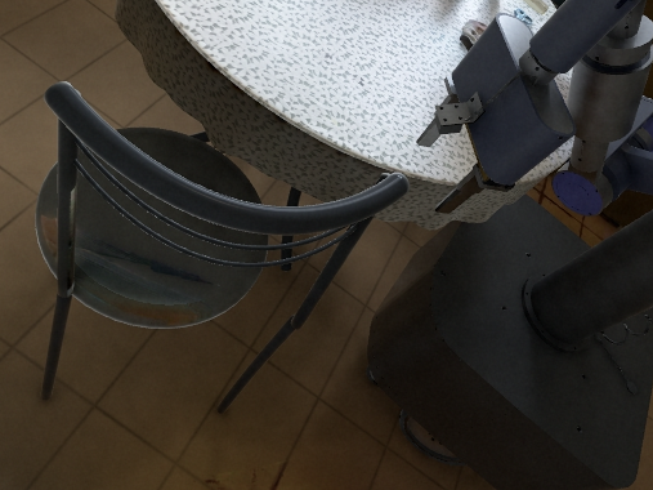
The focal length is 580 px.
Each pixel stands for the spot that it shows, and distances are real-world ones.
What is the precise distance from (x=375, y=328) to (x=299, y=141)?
693mm

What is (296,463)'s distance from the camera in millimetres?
1346

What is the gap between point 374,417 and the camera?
58.50 inches

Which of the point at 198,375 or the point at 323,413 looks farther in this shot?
the point at 323,413

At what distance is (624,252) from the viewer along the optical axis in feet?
3.66

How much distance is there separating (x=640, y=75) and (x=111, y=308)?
2.408ft

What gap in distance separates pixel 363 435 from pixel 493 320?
44.7 cm

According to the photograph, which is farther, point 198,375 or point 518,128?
point 198,375

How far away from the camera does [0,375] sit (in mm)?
1177

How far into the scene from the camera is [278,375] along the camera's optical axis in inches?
56.31

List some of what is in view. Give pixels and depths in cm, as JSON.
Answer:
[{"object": "black chair", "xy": [276, 246], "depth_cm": 68.0}]

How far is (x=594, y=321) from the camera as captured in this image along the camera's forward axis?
1.21 m

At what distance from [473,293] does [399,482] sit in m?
0.51

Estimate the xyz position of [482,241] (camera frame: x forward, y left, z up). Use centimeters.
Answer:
(136.7, -36.5, 0.8)

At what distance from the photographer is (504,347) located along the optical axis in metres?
1.23

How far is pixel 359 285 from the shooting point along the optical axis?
65.68 inches

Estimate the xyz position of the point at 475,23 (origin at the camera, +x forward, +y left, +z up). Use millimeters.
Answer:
(1172, -305, 451)

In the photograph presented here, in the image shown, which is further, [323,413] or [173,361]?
[323,413]
